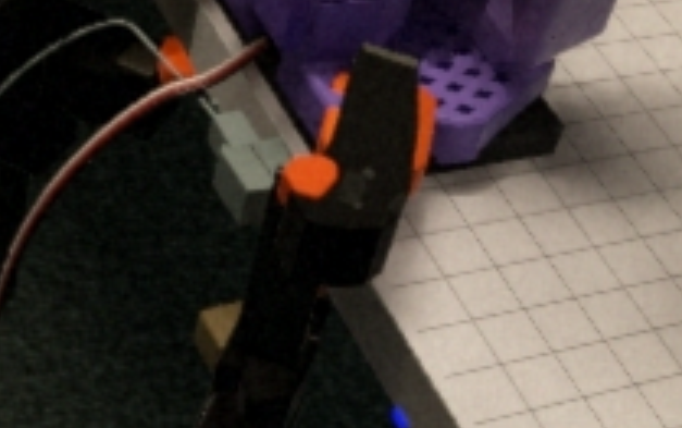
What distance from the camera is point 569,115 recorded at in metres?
0.59

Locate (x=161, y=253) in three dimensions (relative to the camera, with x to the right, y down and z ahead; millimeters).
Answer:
(-153, 33, 1549)

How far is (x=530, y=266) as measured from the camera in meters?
0.53

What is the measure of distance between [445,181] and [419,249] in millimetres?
33

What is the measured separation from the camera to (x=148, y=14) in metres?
1.78

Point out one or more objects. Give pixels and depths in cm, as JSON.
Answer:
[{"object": "cable", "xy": [158, 99], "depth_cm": 56.3}, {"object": "clamp", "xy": [269, 344], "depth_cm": 52.7}]

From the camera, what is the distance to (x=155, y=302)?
150.6cm

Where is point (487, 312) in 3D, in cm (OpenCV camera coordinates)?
(4.2, 2.8, 51.4)

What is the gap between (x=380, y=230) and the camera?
0.47 meters

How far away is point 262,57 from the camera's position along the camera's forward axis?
22.30 inches

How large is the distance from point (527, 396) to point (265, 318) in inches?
3.14

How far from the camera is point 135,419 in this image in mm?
1411

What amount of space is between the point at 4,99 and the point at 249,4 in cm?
12.4

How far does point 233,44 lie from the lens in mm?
578
